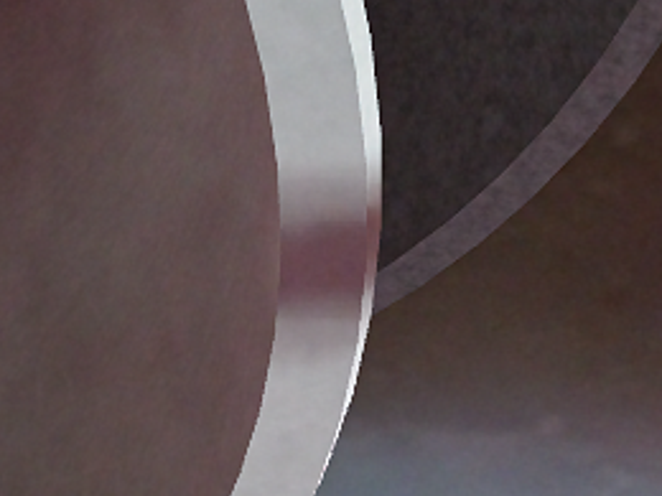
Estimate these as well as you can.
Q: From the spot at [334, 258], how far is the spot at [49, 174]? Answer in m. Digits only.
A: 0.133
Q: closest to cam between the spot at [49, 174] and the spot at [276, 59]?
A: spot at [276, 59]
Q: which is nearer, the spot at [523, 281] or the spot at [574, 24]
A: spot at [574, 24]
Q: how far away is the spot at [574, 24] from the spot at [276, 59]
Answer in m. Digits only.
A: 0.166
Q: For this image, is the spot at [334, 258] less than 0.4 m away from the camera?
A: yes
Q: Which is nearer in depth, the spot at [421, 217] or the spot at [47, 466]?
A: spot at [47, 466]
